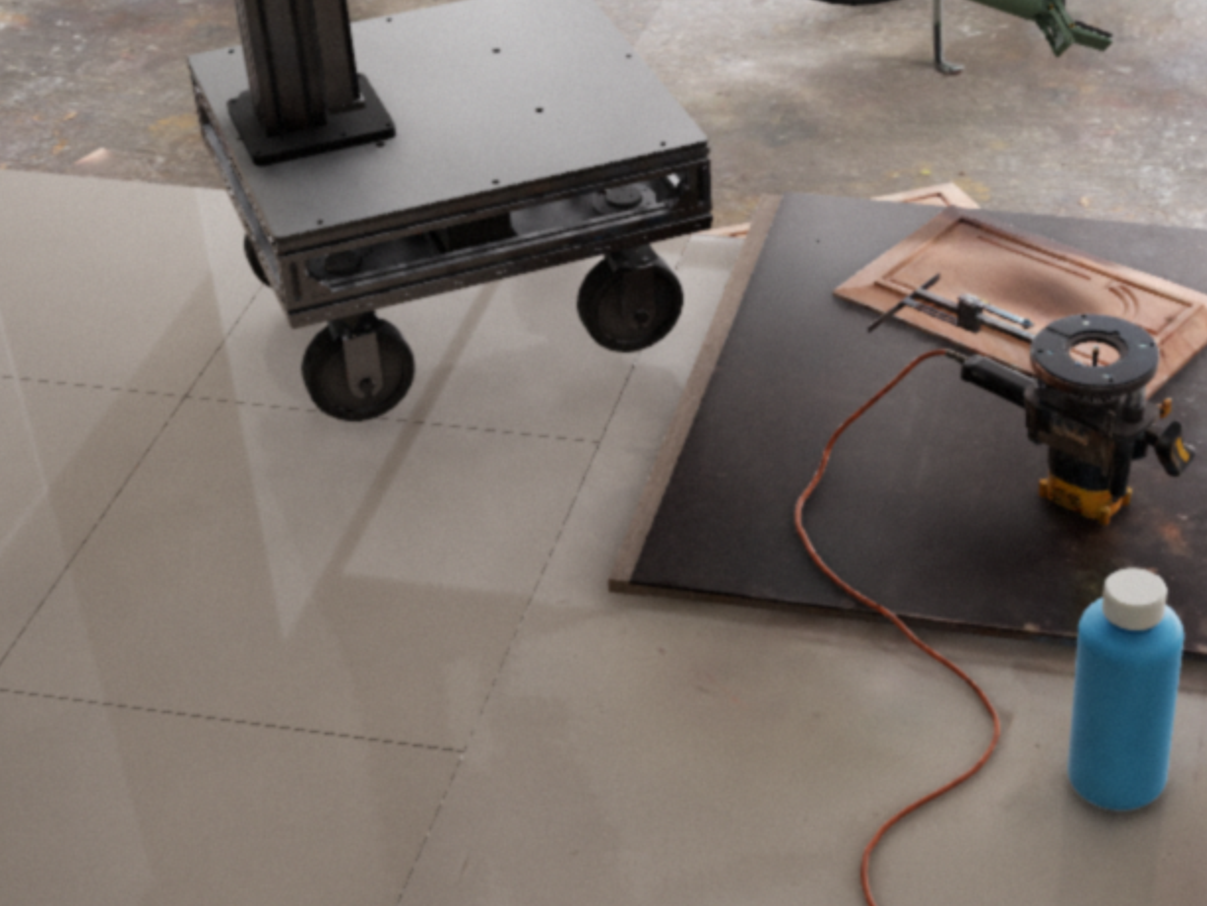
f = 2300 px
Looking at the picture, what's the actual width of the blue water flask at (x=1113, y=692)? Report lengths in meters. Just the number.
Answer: 0.11
